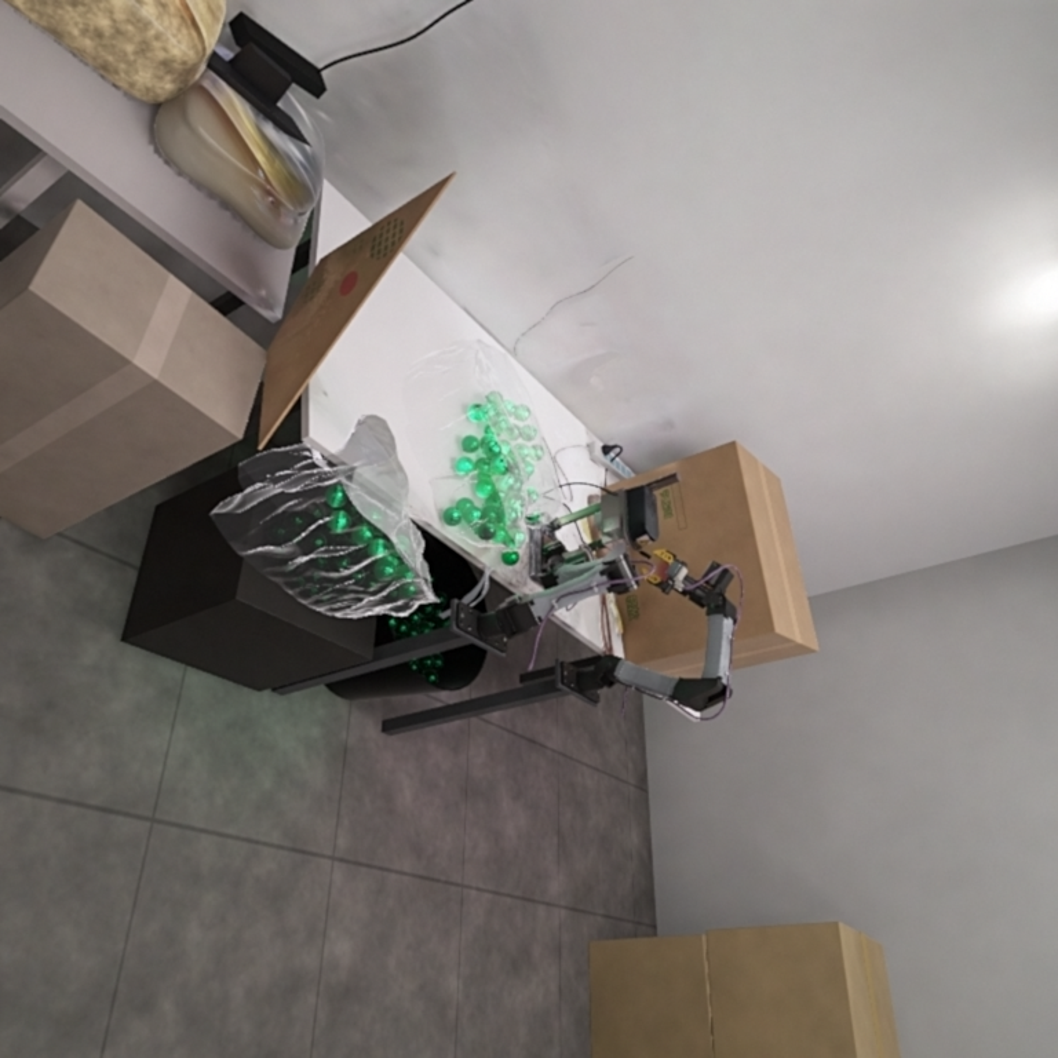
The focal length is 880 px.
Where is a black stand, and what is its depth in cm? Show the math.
Position in the image: (252, 83)
Opposite edges: (254, 107), (285, 71)
Size in pixels = sqrt((285 - 254)^2 + (107 - 71)^2) = 48 px
Actual size: about 9.9 cm
Distance = focal length * actual size / size in pixels = 880 * 9.9 / 48 = 181.5 cm
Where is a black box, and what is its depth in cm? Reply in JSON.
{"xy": [179, 608], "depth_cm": 209.3}
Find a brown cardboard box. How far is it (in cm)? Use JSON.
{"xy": [86, 324], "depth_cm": 152.1}
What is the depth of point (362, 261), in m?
1.800
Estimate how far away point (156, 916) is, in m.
2.068
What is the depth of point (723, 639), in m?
2.290
